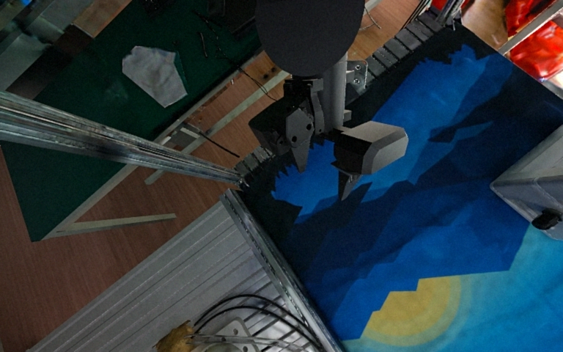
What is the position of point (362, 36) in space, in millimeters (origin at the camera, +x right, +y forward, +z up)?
(593, 1348, 1023)

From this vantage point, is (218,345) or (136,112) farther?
(136,112)

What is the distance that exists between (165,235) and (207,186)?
1.754 ft

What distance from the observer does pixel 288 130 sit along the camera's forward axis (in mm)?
156

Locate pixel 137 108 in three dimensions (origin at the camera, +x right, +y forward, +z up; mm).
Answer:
(-571, 729, 269)

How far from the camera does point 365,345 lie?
0.471 metres

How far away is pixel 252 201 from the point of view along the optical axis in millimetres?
582

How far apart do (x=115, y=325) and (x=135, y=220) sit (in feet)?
2.533

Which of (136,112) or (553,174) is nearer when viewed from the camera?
(553,174)

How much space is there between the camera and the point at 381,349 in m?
0.465

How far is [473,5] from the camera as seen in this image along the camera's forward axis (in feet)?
3.979

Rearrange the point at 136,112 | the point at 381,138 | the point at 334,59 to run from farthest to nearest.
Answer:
1. the point at 136,112
2. the point at 381,138
3. the point at 334,59

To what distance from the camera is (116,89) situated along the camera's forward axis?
0.766 m

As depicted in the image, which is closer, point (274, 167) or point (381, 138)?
point (381, 138)

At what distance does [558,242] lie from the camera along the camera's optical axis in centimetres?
41.8

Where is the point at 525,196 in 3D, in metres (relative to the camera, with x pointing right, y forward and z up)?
(0.522, 0.393, -0.043)

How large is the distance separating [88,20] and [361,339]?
1.570 m

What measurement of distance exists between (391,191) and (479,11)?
164.8 cm

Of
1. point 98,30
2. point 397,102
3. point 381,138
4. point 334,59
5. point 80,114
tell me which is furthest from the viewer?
point 98,30

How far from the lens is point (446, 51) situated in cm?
51.3

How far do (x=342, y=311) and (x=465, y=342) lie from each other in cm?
27.5

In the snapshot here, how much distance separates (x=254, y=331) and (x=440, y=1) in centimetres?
207.5

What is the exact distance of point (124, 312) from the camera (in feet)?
1.813
